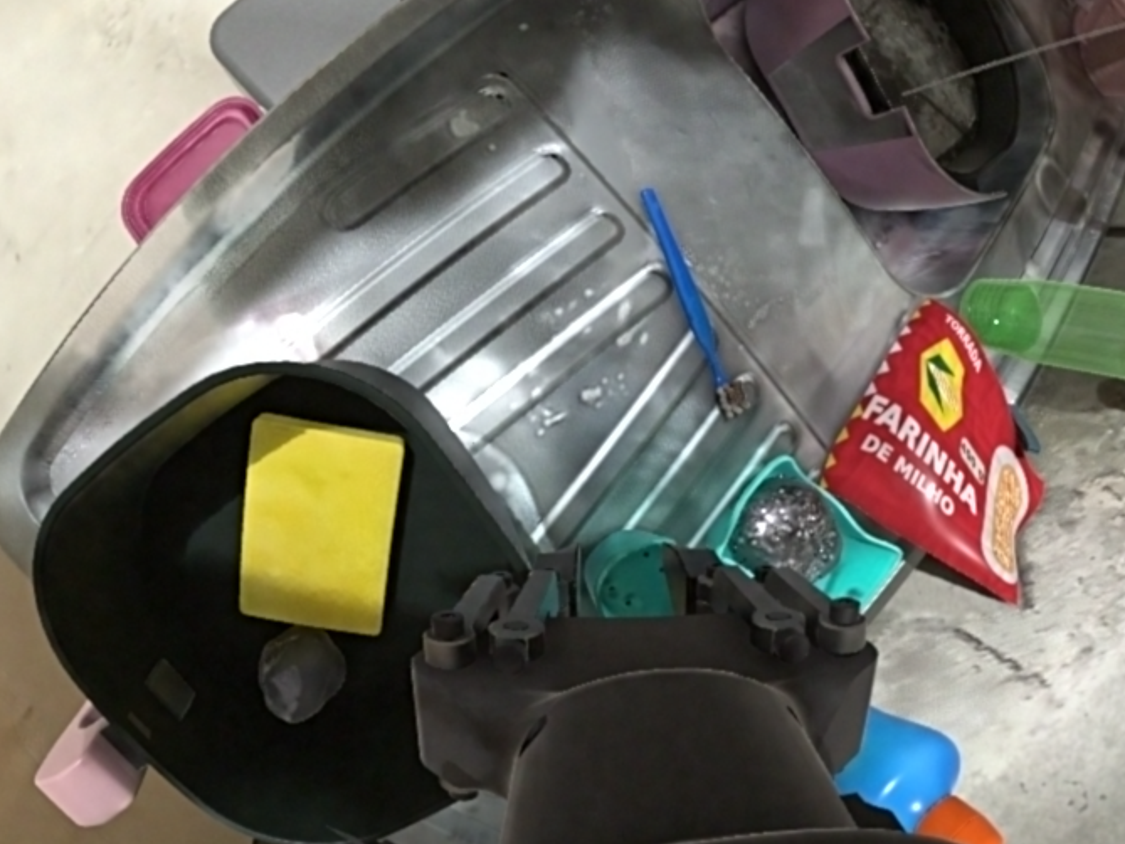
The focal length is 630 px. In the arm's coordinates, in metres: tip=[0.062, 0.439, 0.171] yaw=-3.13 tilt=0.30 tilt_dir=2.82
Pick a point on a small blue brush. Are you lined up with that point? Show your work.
Small blue brush: at (673, 259)
Spot straight below the gripper: (535, 458)
Offset right in the image ≈ 0.086 m
Offset up in the image ≈ 0.117 m
Image right, in the arm's axes = (cos(yaw), sin(yaw)) = (cos(-3.13), sin(-3.13)) = (-1.000, -0.012)
Image up, in the arm's axes = (-sin(yaw), cos(yaw)) = (0.012, -1.000)
Move = offset right · image right + offset up · image up = 0.086 · (-1.000, -0.012) + 0.117 · (0.012, -1.000) = (-0.085, -0.118) m
Goal = tip + move = (0.062, 0.439) + (-0.085, -0.118) = (-0.023, 0.321) m
Length of the move = √((-0.085)² + (-0.118)²) = 0.145 m
Lined up (within 0.02 m)? 0.145 ≥ 0.02, so no
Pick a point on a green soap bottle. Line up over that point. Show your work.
Green soap bottle: at (1041, 320)
Spot straight below the gripper: (535, 458)
Offset right in the image ≈ 0.356 m
Offset up in the image ≈ 0.080 m
Image right, in the arm's axes = (cos(yaw), sin(yaw)) = (cos(-3.13), sin(-3.13)) = (-1.000, -0.012)
Image up, in the arm's axes = (-sin(yaw), cos(yaw)) = (0.012, -1.000)
Move = offset right · image right + offset up · image up = 0.356 · (-1.000, -0.012) + 0.080 · (0.012, -1.000) = (-0.355, -0.084) m
Goal = tip + move = (0.062, 0.439) + (-0.355, -0.084) = (-0.293, 0.355) m
Length of the move = √((-0.355)² + (-0.084)²) = 0.365 m
Lined up to begin with (within 0.02 m)? 0.365 ≥ 0.02, so no
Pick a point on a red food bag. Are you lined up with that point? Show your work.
Red food bag: at (917, 429)
Spot straight below the gripper: (535, 458)
Offset right in the image ≈ 0.254 m
Offset up in the image ≈ 0.004 m
Image right, in the arm's axes = (cos(yaw), sin(yaw)) = (cos(-3.13), sin(-3.13)) = (-1.000, -0.012)
Image up, in the arm's axes = (-sin(yaw), cos(yaw)) = (0.012, -1.000)
Move = offset right · image right + offset up · image up = 0.254 · (-1.000, -0.012) + 0.004 · (0.012, -1.000) = (-0.254, -0.007) m
Goal = tip + move = (0.062, 0.439) + (-0.254, -0.007) = (-0.192, 0.432) m
Length of the move = √((-0.254)² + (-0.007)²) = 0.254 m
Lined up (within 0.02 m)? 0.254 ≥ 0.02, so no
